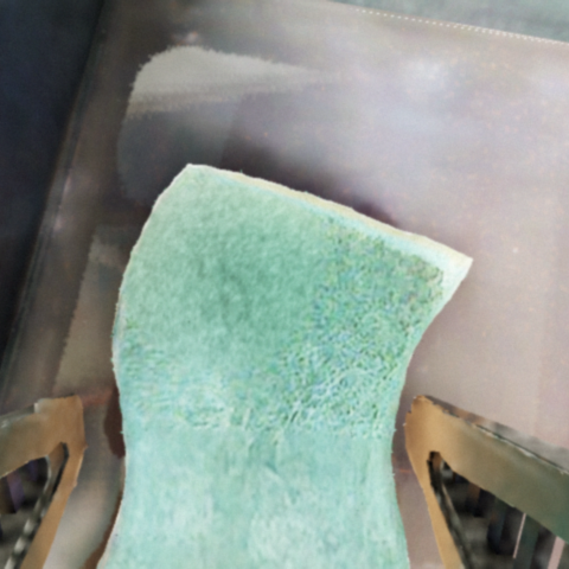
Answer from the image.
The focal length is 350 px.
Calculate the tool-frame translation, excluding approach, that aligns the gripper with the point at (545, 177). right: 8.8cm / up: 5.5cm
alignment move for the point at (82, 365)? left: 4.6cm / up: 0.6cm
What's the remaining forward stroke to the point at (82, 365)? roughly 1.5cm
